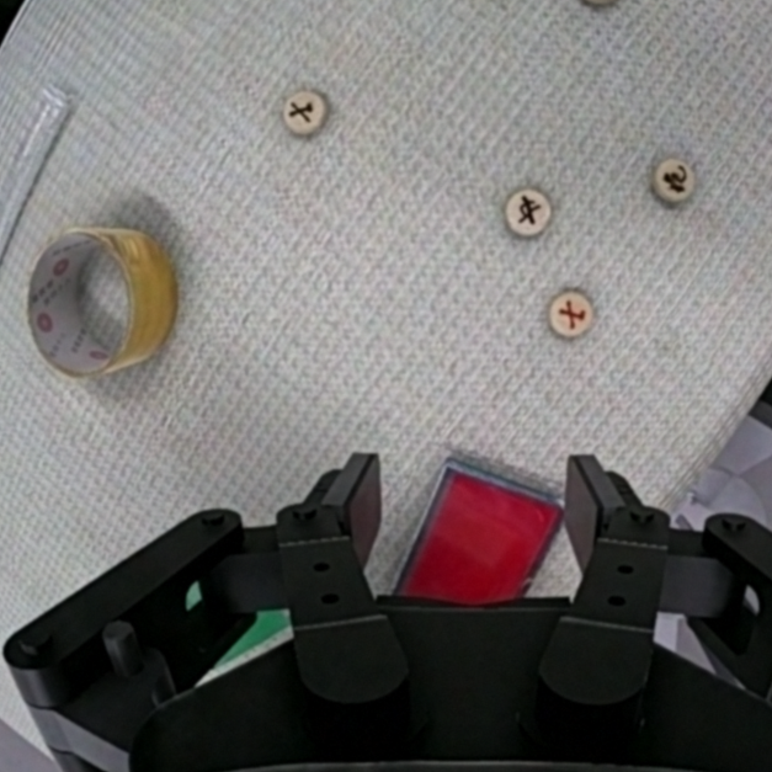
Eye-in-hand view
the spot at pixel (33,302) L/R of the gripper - left
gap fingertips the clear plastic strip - 39 centimetres
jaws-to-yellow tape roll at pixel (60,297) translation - 27 centimetres left, 5 centimetres up, 16 centimetres forward
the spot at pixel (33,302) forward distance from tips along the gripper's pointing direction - 14 centimetres
